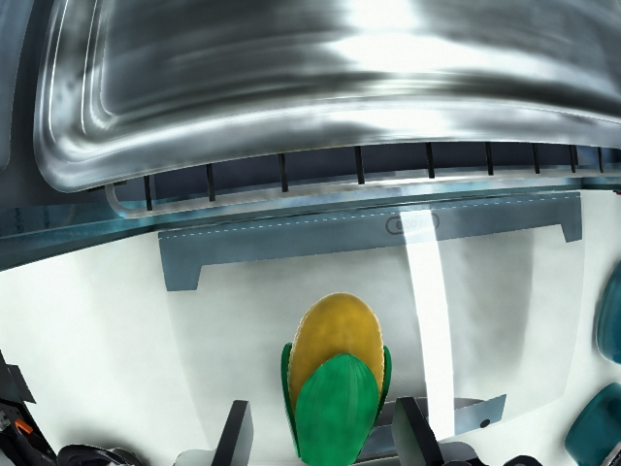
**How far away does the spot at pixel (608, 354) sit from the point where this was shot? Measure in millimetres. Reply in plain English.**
From where the picture was taken, the spot at pixel (608, 354) is about 165 mm away.

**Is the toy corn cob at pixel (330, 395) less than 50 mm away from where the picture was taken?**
no

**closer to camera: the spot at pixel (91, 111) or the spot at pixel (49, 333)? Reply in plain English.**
The spot at pixel (91, 111) and the spot at pixel (49, 333) differ in depth, and the closer of them is the spot at pixel (91, 111).

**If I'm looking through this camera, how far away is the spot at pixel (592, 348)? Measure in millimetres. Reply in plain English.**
The camera is separated from the spot at pixel (592, 348) by 186 mm.

